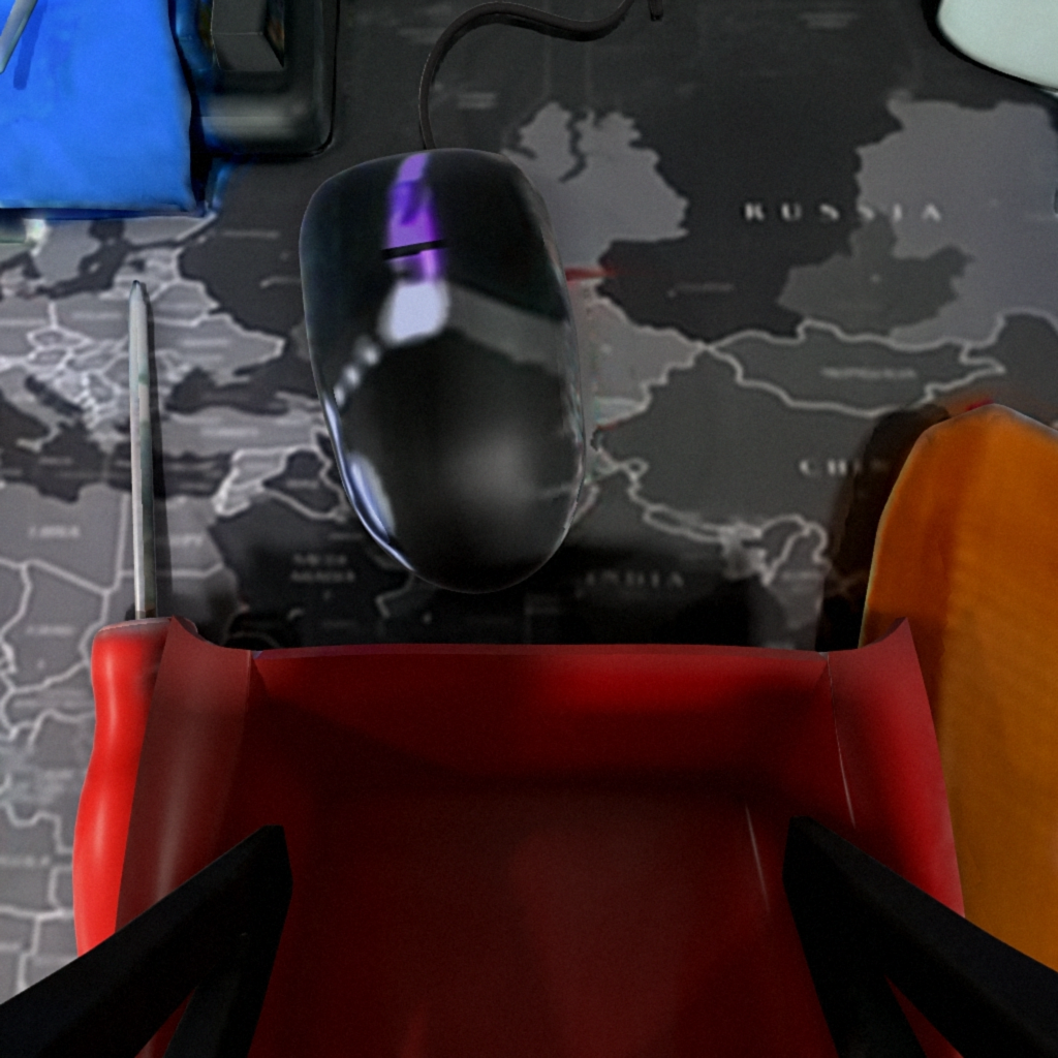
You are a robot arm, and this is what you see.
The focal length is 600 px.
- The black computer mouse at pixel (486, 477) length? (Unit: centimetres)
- 11.3 centimetres
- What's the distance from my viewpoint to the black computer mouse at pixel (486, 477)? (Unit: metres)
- 0.128 metres
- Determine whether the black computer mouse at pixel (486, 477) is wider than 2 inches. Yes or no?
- Yes
